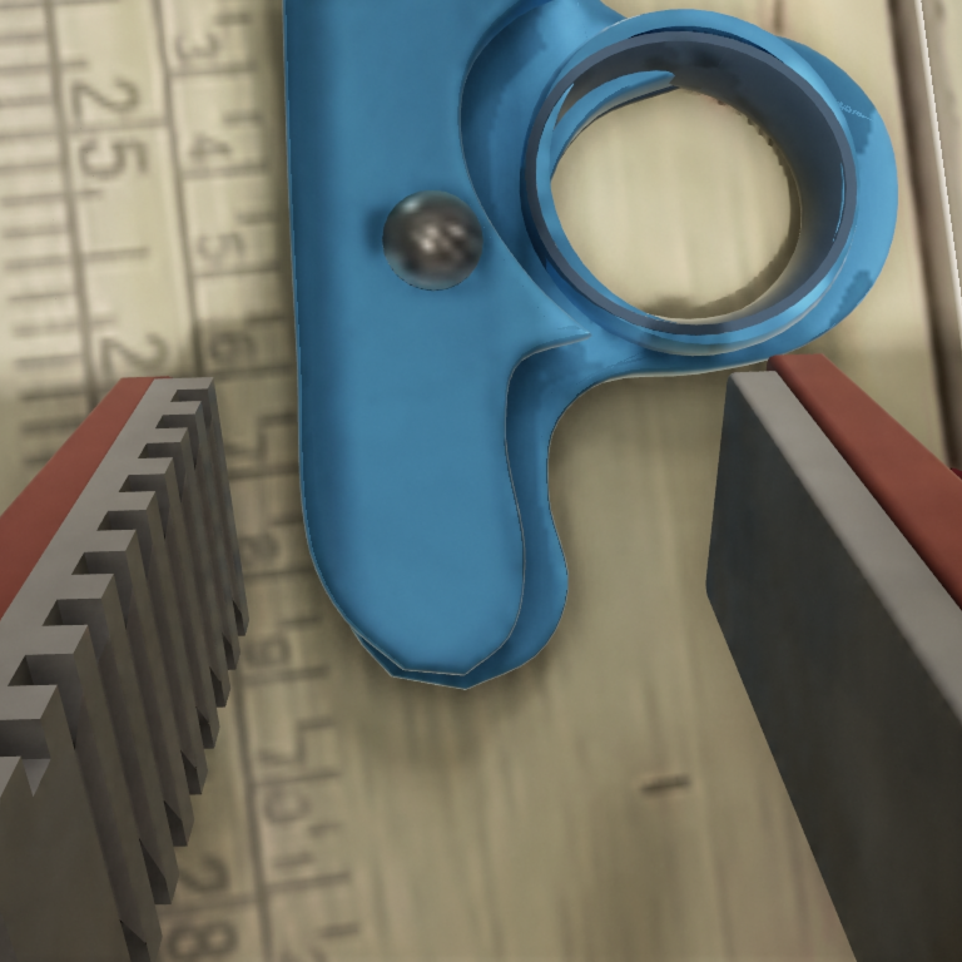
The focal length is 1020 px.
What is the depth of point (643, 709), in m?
0.101
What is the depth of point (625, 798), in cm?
10.0
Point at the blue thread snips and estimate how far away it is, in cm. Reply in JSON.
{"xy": [436, 102], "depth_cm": 8.9}
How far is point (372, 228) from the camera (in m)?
0.089
